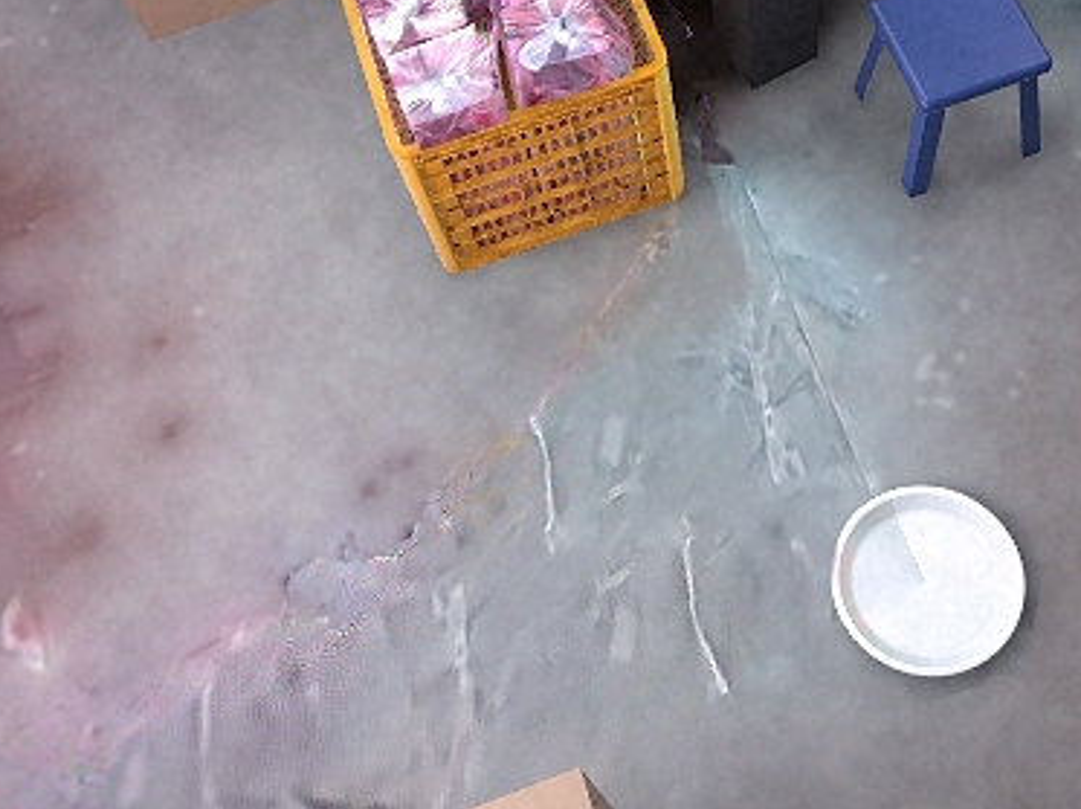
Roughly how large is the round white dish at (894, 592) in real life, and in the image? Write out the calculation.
Real size ≈ 29.0 cm
Edge pixels: (832, 581), (1025, 581)
Apparent size = 1025 - 832 = 193 px
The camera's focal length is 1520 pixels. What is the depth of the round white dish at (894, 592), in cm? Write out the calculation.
Depth = focal length * real size / apparent size = 1520 * 29.0 / 193 = 228.4 cm
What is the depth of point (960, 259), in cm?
261.5
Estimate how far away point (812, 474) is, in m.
2.461
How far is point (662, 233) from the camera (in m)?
2.695
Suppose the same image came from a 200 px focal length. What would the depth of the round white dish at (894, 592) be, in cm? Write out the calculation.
Depth = focal length * real size / apparent size = 200 * 29.0 / 193 = 30.1 cm
